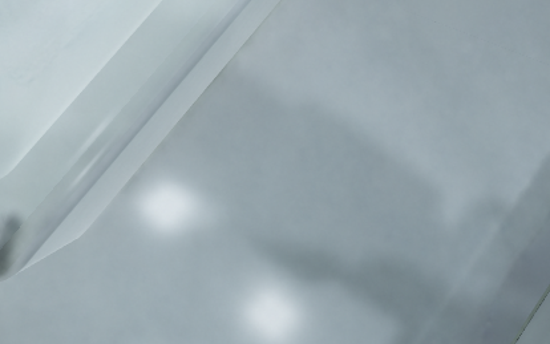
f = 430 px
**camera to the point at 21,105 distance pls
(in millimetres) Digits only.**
127

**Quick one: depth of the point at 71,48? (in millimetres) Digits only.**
134

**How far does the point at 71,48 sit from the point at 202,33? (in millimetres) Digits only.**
55

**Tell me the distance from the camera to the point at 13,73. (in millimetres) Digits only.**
143

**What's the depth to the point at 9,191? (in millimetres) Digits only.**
94

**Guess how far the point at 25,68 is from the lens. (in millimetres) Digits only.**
142

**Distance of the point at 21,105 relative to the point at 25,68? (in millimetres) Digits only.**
24

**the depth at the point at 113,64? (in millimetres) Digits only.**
104

